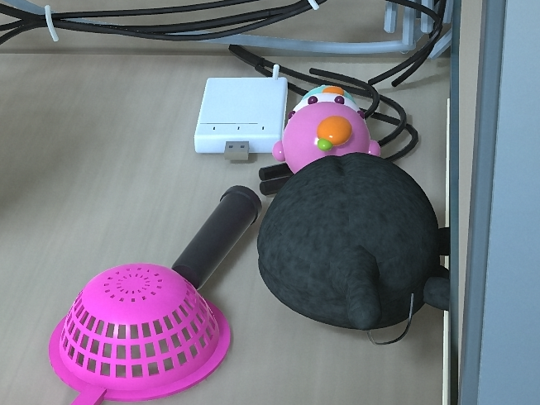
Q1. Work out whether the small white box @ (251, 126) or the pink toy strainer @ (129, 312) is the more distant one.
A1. the small white box

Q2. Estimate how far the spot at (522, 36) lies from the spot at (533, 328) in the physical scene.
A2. 3.0 in

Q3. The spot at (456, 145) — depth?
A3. 22.7 in

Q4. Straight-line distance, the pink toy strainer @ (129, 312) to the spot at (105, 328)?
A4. 0.4 in

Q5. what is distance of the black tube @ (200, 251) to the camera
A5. 21.5 in

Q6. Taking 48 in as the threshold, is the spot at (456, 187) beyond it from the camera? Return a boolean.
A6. false

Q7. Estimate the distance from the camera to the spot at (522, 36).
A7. 10.3 in

